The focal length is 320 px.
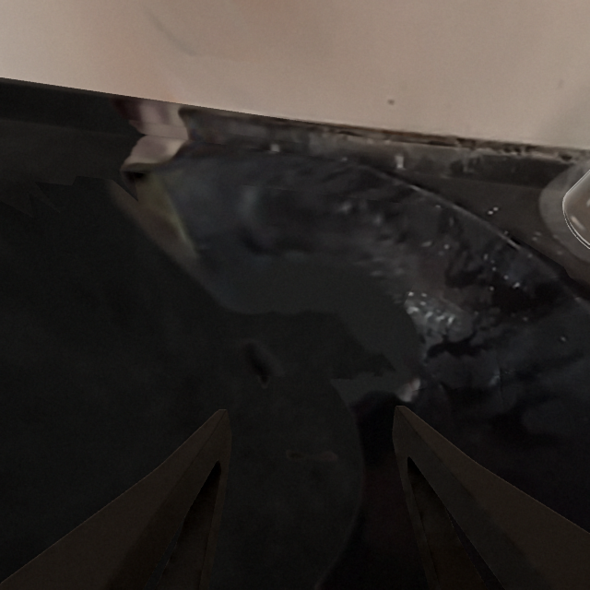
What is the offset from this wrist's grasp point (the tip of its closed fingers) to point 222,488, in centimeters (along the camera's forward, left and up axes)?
(-1.1, 2.7, -1.5)

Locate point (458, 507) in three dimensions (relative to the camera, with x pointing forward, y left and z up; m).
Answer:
(0.064, -0.033, -0.043)

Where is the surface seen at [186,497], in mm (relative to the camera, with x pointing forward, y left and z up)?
(70, 24, -44)

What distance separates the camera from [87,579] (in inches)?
1.76

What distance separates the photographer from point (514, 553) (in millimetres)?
48

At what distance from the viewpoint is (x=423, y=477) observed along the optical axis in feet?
0.296

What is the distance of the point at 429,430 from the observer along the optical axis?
8.4 cm

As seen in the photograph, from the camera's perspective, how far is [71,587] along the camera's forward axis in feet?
0.142

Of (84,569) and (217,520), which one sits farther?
(217,520)

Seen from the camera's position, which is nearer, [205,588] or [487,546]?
[487,546]

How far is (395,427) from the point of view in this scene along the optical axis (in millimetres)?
104

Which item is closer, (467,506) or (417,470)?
(467,506)

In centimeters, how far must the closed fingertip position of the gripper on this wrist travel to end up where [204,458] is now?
3.8

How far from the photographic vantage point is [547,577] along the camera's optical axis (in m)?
0.043

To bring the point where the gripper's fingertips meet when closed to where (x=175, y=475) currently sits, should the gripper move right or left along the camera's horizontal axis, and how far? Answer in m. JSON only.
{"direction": "left", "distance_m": 0.031}

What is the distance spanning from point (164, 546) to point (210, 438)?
2.7 cm

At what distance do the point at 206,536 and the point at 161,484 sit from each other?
30 millimetres

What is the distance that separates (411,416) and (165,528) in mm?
68

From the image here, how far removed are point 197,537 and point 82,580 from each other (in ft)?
0.148

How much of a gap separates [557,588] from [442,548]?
0.046 m

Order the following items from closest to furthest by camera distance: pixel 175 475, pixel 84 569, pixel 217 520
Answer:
pixel 84 569 < pixel 175 475 < pixel 217 520

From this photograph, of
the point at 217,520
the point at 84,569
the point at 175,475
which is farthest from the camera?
the point at 217,520

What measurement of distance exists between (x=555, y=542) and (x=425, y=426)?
0.039 metres

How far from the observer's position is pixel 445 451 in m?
0.074

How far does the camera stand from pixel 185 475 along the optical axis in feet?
0.228

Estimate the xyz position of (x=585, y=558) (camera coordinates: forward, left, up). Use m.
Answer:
(0.045, -0.041, -0.037)
